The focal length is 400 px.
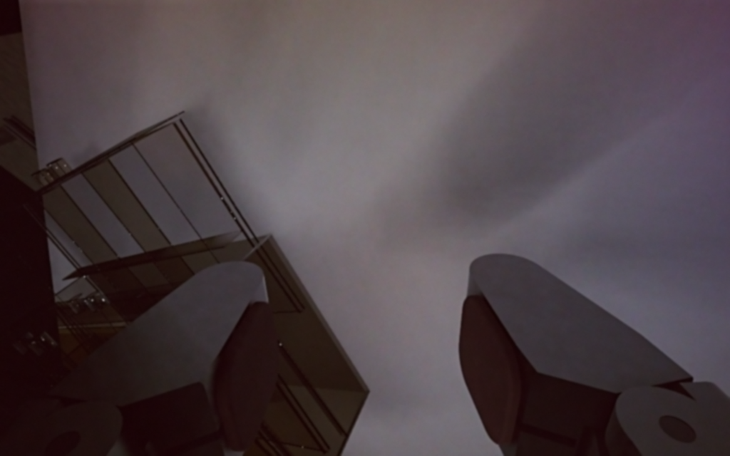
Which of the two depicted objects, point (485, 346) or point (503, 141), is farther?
point (503, 141)

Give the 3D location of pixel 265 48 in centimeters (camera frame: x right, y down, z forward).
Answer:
(-3.8, -6.9, 15.2)

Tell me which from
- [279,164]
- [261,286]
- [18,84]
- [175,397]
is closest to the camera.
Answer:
[175,397]

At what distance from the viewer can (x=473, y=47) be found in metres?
0.123

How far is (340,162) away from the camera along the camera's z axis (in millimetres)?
169

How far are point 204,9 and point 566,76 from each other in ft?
0.437

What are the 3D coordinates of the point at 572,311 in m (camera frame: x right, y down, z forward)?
(0.049, 0.020, 0.094)

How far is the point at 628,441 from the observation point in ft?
0.209

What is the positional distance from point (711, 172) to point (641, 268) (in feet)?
0.131

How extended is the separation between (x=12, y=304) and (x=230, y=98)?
161.4cm

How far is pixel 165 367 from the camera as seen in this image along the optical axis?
8.2 centimetres

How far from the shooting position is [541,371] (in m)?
0.078

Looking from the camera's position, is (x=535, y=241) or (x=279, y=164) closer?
(x=535, y=241)

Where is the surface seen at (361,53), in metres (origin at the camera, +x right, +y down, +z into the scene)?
(-0.001, -0.061, 0.138)

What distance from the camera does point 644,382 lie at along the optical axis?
0.075m

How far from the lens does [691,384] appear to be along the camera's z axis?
0.072 meters

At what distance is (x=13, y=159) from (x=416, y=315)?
1886 millimetres

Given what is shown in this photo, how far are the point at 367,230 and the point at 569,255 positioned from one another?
0.277 feet

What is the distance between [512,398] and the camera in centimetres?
8.4

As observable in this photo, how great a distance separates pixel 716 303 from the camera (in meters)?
0.138

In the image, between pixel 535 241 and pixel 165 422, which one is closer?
pixel 165 422

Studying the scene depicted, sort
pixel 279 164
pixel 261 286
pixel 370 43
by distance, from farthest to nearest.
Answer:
pixel 279 164
pixel 370 43
pixel 261 286

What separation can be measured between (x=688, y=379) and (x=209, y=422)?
0.096 m
